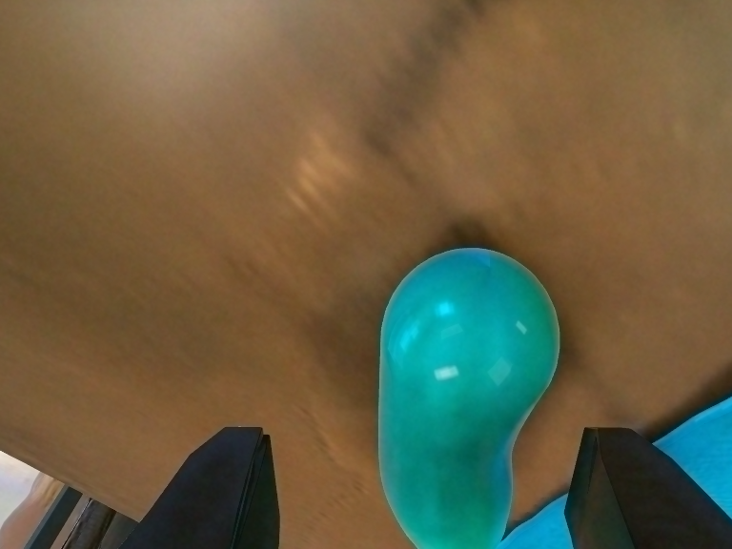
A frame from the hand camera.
If I'm looking through this camera, how far away is the green toy cucumber located at <448, 435>?
(A) 5 centimetres (B) 7 centimetres
Answer: B
quick q: point <639, 229> farther from cam than point <35, 372>?
(A) No (B) Yes
Answer: A
Tell me how far into the scene point <565, 327> sits, measured from the camera.
(A) 3 centimetres (B) 5 centimetres (C) 14 centimetres (D) 8 centimetres
Answer: D
